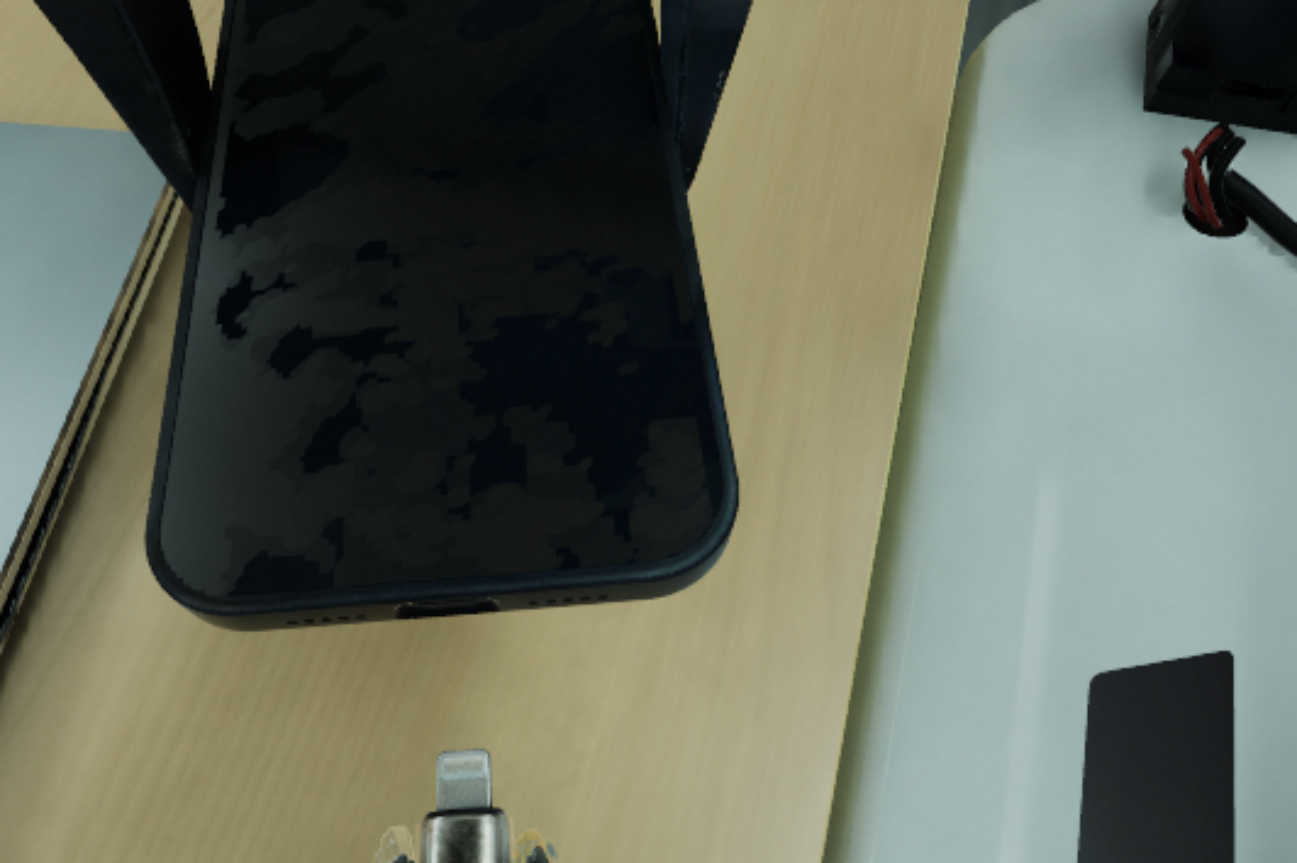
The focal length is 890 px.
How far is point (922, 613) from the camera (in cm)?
24.0
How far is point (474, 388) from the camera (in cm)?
12.8
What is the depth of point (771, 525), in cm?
24.3
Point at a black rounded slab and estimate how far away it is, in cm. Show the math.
Location: (459, 184)
Edges: (178, 312), (706, 312)
Size in pixels = 706 - 178 = 528 px
True size ~ 8.0 cm
Depth = focal length * true size / size in pixels = 890 * 8.0 / 528 = 13.5 cm
